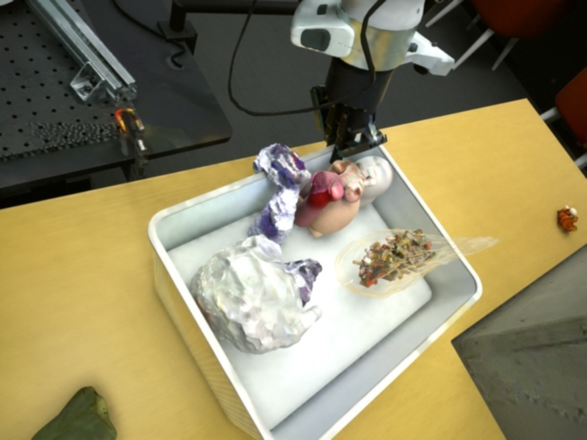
(1) Tell me which of the bag at (377,254) and pixel (26,114) sits nearer to the lens.
Solution: the bag at (377,254)
(2) What's the distance to pixel (161,142) from the camera position (m)?
Solution: 0.641m
(3) Range to pixel (166,4) (m)?
Solution: 1.824m
(4) What distance separates the bag at (377,254) from pixel (420,159) (m)?
Solution: 0.486m
(5) Work out how far pixel (217,314) is from the camera's viewpoint. In m, please.
Solution: 0.391m
